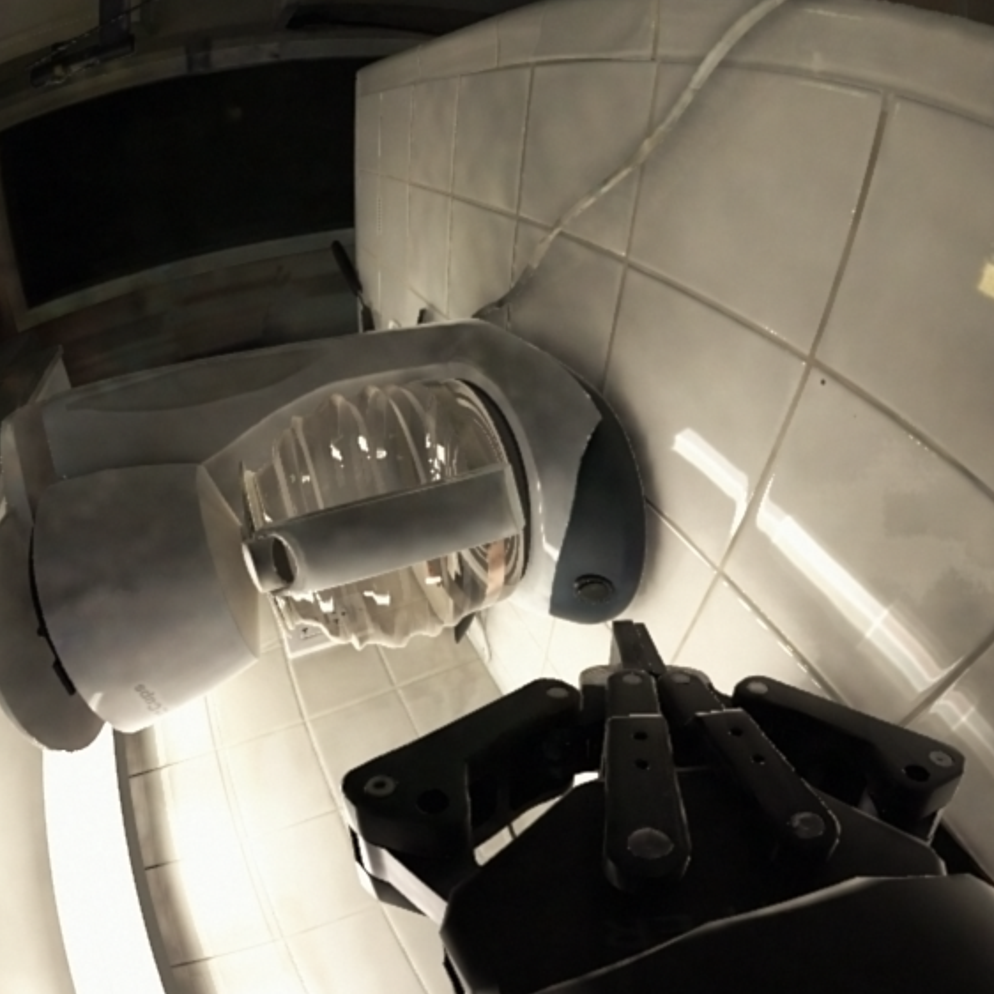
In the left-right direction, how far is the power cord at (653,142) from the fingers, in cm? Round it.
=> For the power cord at (653,142): 2 cm to the right.
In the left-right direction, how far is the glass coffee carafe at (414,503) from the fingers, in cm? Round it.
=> For the glass coffee carafe at (414,503): 7 cm to the left.
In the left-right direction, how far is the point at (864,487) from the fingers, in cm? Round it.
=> For the point at (864,487): 9 cm to the right.
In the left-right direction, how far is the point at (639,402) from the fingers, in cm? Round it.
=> For the point at (639,402): 2 cm to the right.
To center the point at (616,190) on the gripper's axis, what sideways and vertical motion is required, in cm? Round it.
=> To line the gripper up with the point at (616,190) in its own frame, it should move 1 cm to the right and 19 cm up.
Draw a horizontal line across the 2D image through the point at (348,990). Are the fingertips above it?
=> Yes.
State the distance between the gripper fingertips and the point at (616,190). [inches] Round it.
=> 8 in away.
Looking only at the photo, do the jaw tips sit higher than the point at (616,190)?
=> No.
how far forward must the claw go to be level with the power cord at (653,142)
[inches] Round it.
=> About 2 in along the axis.
